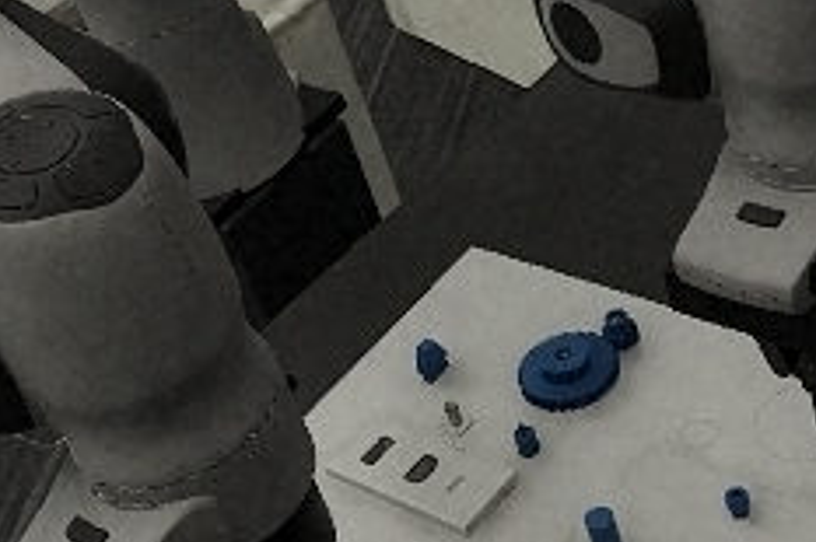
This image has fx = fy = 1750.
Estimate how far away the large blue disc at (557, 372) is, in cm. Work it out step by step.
Real span: about 6.3 cm
Edge pixels: (518, 372), (619, 372)
Span in the image = 619 - 518 = 101 px
Distance from the camera = focal length * real span / span in the image = 1750 * 6.3 / 101 = 109.2 cm
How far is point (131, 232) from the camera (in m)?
0.590
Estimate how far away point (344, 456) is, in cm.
108.8
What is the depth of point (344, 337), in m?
1.192
